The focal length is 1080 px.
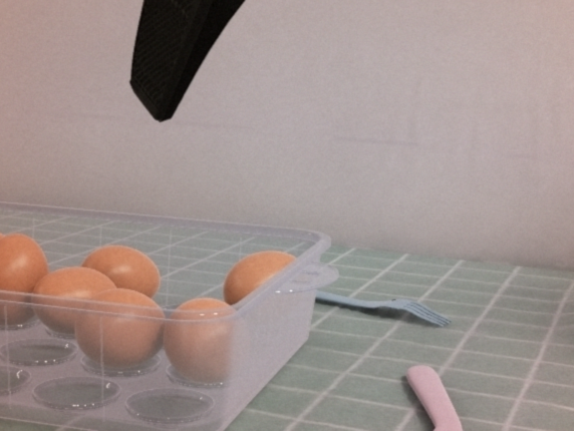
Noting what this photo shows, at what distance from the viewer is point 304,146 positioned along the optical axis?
957 mm

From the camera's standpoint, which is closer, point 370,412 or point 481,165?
point 370,412

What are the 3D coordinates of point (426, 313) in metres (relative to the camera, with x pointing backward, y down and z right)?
(-0.717, 0.065, 0.092)

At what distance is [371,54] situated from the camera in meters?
0.924

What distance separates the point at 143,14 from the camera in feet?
0.997

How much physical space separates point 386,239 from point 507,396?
37.8cm

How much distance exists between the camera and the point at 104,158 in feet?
3.369

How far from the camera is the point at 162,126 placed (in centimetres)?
100.1

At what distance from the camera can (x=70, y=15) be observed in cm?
101.7

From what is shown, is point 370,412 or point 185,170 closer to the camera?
point 370,412

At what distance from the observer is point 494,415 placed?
21.43 inches

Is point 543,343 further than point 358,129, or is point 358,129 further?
point 358,129

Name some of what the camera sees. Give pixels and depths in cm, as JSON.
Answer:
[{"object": "blue fork", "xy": [430, 317], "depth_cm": 71.0}, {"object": "pink knife", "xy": [436, 408], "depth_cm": 52.7}]

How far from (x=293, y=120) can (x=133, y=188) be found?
0.571 feet

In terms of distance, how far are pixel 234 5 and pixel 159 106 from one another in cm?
3.6

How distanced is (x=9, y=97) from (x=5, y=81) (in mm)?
16

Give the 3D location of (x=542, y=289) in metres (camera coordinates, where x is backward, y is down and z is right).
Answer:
(-0.825, 0.057, 0.195)

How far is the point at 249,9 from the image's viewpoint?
3.135ft
